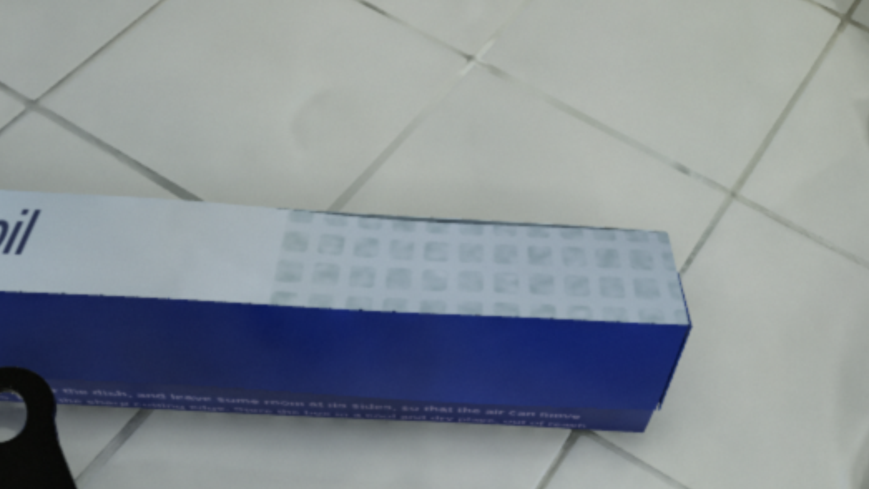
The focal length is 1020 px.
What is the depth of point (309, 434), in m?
0.30
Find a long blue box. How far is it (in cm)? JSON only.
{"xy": [85, 265], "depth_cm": 26.4}
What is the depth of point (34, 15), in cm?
37.9
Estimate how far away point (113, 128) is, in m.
0.36
